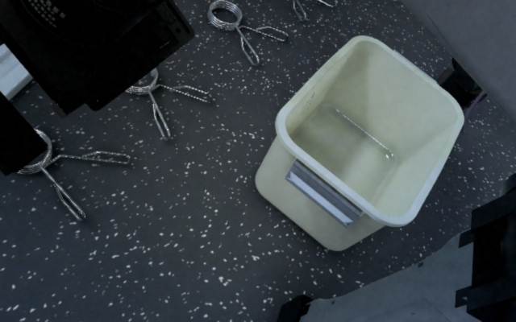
the cream bin est. width: 19.9 centimeters
the cream bin at pixel (314, 161) to the silver spring clip at pixel (31, 170) straight line: 33.1 centimeters
the cream bin observed depth: 54.4 centimeters
